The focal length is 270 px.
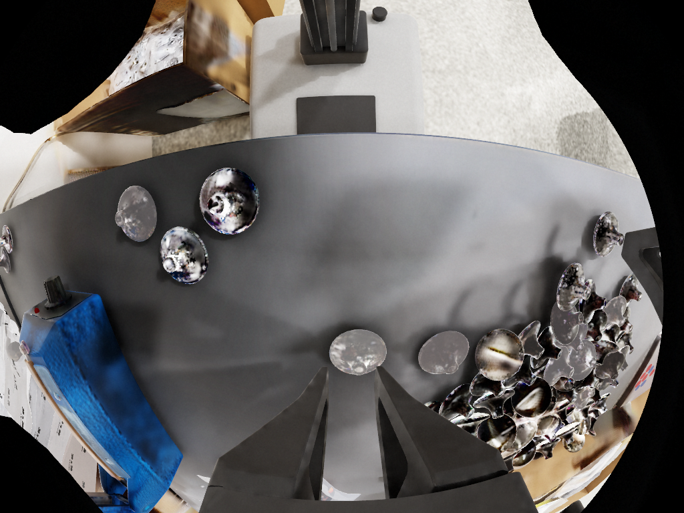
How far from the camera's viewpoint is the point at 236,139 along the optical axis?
80.1 centimetres

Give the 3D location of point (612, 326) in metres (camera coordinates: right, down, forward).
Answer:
(0.209, 0.055, 0.128)

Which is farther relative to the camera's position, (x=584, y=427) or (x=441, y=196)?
(x=584, y=427)

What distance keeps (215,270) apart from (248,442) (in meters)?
0.094

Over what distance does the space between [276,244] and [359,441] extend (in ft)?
0.523

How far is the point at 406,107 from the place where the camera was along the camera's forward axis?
1.976 feet

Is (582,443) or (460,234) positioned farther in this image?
(582,443)

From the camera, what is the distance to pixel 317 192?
0.116 m

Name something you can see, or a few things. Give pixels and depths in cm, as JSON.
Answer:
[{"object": "blue bag heat sealer", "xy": [139, 442], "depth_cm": 13.6}, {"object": "knob", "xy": [350, 345], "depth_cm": 13.1}]

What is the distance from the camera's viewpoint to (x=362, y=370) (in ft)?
0.405

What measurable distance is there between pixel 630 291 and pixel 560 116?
3.551 feet

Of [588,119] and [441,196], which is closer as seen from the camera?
[441,196]

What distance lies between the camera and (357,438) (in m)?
0.170

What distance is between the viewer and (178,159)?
110mm

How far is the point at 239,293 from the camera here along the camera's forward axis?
5.20 inches

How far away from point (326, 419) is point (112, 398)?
0.537 ft

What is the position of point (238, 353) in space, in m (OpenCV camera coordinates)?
(-0.062, 0.058, 0.145)

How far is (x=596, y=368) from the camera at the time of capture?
0.439 feet
